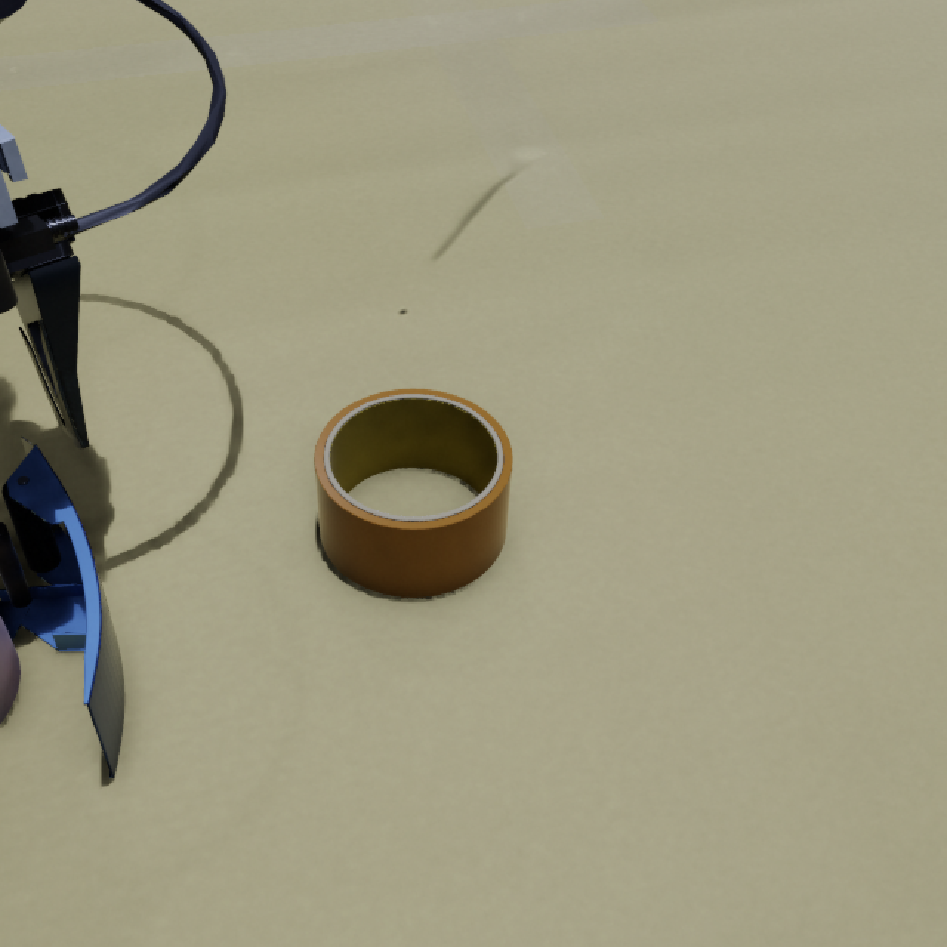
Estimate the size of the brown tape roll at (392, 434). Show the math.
Actual size ≈ 10.1 cm
Edge pixels: (413, 389), (413, 597)
Size in pixels = 597 − 389 = 208 px
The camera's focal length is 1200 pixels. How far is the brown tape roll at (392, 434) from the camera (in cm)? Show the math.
Depth = focal length × actual size / size in pixels = 1200 × 10.1 / 208 = 58.3 cm
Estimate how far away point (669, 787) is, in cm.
48.8
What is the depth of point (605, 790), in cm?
48.6
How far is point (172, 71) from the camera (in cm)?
87.9
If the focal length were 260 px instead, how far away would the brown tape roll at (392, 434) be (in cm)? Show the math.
Depth = focal length × actual size / size in pixels = 260 × 10.1 / 208 = 12.6 cm
